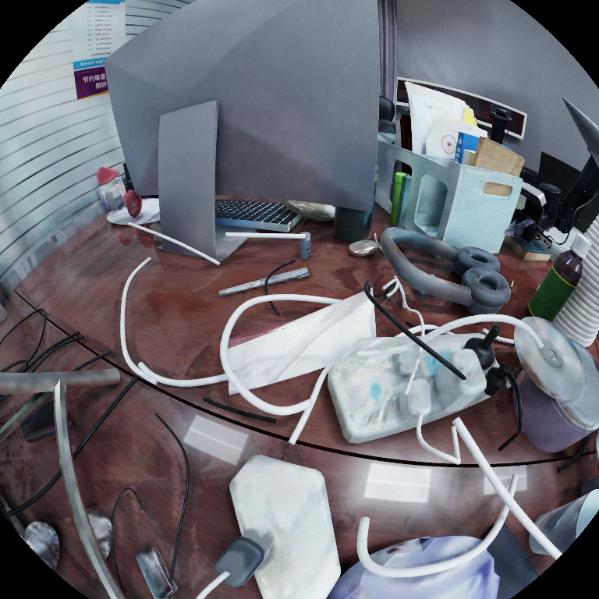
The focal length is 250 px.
How far do you reckon the headphones at x=492, y=288 is from pixel x=297, y=69?
Answer: ~0.445m
What's the z-distance of the headphones at x=492, y=288 from the camera?
Answer: ~0.320m
Work out whether pixel x=258, y=75 or pixel x=213, y=235 is the more distant one.
Answer: pixel x=213, y=235
Depth order question: does pixel x=235, y=125 come after pixel x=463, y=77 going away from the camera?
Answer: no
Would you say pixel x=297, y=69 is behind pixel x=411, y=86, depth-wise, from the camera's view?
Answer: no
Give me the range from the camera to pixel x=28, y=345.
Answer: ~0.290m
